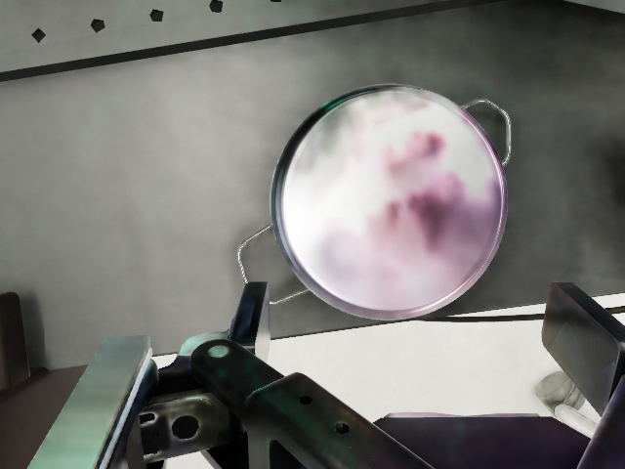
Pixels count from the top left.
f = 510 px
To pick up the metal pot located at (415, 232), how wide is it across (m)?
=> 0.084 m
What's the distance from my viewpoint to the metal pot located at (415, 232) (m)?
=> 0.179 m
